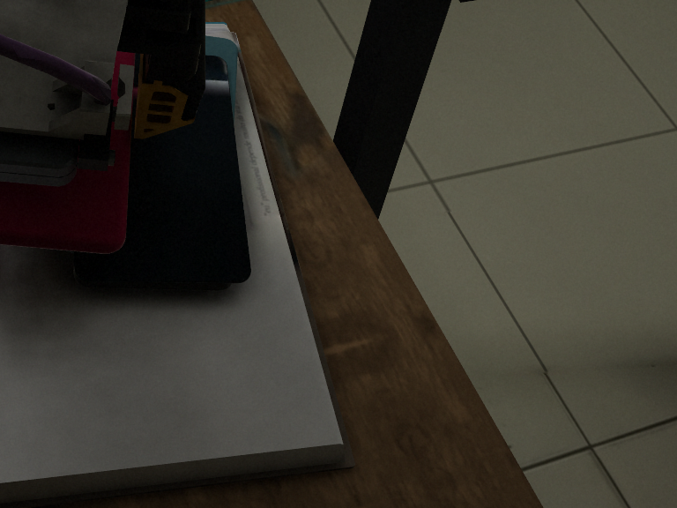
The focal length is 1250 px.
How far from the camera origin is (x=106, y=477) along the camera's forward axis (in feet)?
1.720

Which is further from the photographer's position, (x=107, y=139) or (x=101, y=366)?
(x=101, y=366)

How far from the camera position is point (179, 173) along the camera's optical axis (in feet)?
1.997

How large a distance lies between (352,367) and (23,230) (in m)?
0.173

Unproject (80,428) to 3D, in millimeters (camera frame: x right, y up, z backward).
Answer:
(-110, -74, -530)

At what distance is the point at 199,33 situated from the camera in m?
0.511

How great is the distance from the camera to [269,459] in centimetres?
54.6

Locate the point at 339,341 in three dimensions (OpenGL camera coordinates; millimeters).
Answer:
(1, -43, -610)

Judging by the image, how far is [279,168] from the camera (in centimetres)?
67.5

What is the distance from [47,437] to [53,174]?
123mm

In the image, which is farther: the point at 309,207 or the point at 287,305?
the point at 309,207

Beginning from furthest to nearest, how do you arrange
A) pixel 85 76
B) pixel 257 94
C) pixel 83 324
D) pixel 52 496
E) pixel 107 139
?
pixel 257 94 → pixel 83 324 → pixel 52 496 → pixel 107 139 → pixel 85 76

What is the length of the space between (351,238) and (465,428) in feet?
0.400

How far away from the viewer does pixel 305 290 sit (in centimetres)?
62.3

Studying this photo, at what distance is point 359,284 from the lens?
635 mm

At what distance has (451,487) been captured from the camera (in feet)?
1.871

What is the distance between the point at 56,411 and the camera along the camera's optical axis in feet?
1.748

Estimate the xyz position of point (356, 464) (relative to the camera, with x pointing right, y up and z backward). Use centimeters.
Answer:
(0.8, -9.6, -56.8)

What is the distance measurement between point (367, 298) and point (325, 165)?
91 millimetres

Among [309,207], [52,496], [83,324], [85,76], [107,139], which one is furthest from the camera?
[309,207]

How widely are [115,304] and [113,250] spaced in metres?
0.049

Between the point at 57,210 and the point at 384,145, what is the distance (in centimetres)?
54.2

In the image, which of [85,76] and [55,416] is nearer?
[85,76]
